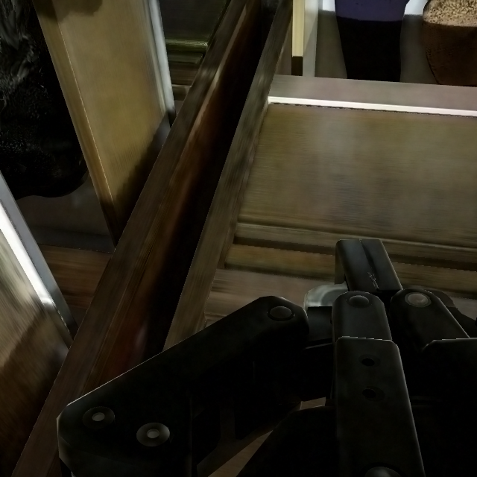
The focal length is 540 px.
Image-frame vertical shift to point the gripper at the point at (122, 364): Down
in-plane offset from the gripper's centerline to the point at (231, 472): 44 mm to the left, 159 mm down
Euclidean distance to the point at (152, 133) from fingertips: 350 mm
the point at (231, 472) range from camera: 294 mm
lateral correction for the point at (122, 364): Left
the point at (122, 364) ahead of fingertips along the approach axis: 160 mm
